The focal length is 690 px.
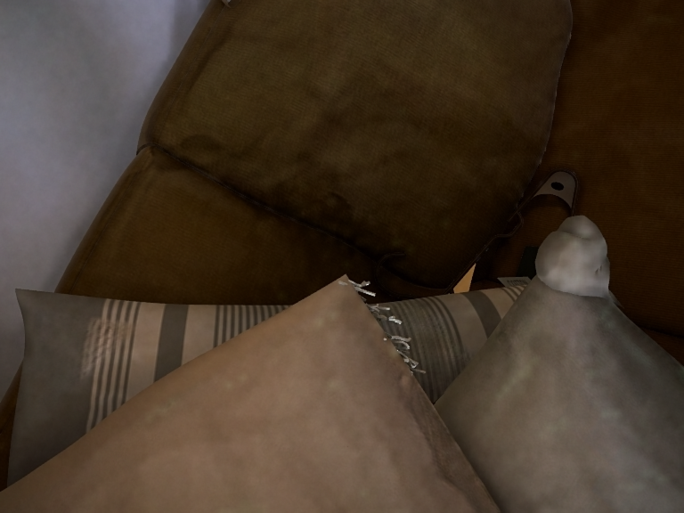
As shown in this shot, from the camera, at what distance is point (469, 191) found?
89.3cm

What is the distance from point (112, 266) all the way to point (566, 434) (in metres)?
0.504

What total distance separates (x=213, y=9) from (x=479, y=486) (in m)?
0.685

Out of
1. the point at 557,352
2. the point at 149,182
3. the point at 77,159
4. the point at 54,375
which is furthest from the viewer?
the point at 77,159

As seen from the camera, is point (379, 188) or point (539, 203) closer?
point (379, 188)

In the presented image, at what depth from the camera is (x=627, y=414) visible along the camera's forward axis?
50.6cm

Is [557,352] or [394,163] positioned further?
[394,163]

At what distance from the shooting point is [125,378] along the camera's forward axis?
0.634 meters

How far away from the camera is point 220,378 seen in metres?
0.502

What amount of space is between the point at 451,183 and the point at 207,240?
320 mm

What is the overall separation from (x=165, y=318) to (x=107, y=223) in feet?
0.553

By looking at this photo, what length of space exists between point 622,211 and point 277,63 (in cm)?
46.8

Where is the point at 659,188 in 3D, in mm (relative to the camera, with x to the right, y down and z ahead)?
(391, -84, 850)

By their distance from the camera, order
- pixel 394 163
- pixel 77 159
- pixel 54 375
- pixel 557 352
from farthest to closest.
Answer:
pixel 77 159 → pixel 394 163 → pixel 54 375 → pixel 557 352

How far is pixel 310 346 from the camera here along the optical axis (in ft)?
1.681

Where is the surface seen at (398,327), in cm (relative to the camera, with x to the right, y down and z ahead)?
(5.9, 7.4, 72.5)

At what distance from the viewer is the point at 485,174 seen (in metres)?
0.892

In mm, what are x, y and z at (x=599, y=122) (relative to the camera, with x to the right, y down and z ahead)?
(350, -182, 938)

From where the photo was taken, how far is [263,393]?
49.0 cm

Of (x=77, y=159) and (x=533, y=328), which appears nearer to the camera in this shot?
(x=533, y=328)

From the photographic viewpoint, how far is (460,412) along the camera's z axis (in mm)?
552

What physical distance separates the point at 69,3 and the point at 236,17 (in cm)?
23.3

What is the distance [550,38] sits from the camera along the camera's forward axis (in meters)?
0.961
